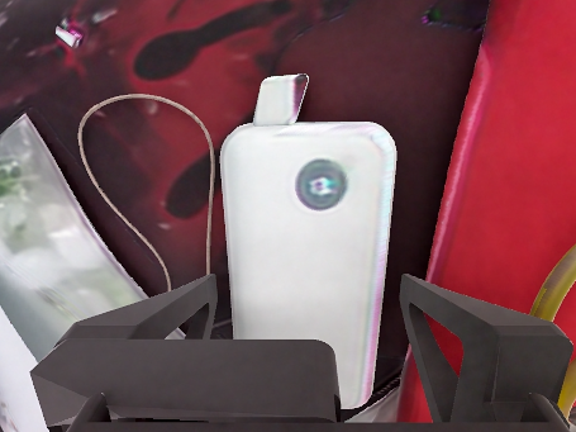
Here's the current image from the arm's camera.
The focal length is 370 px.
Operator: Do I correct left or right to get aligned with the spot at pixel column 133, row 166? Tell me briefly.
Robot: Hmm, left.
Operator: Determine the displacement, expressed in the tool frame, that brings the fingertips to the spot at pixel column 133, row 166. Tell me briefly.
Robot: Move 7.9 cm left, 5.4 cm up and 1.4 cm forward.
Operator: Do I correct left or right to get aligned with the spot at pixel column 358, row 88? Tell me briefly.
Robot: Hmm, right.
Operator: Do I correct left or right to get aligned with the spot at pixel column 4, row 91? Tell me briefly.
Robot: Hmm, left.
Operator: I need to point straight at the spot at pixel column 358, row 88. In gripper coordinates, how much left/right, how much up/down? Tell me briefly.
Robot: Shift 2.0 cm right and 8.8 cm up.
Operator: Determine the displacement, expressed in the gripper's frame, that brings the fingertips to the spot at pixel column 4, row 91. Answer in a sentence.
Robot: The gripper should go 13.0 cm left, 8.6 cm up and 1.6 cm forward.
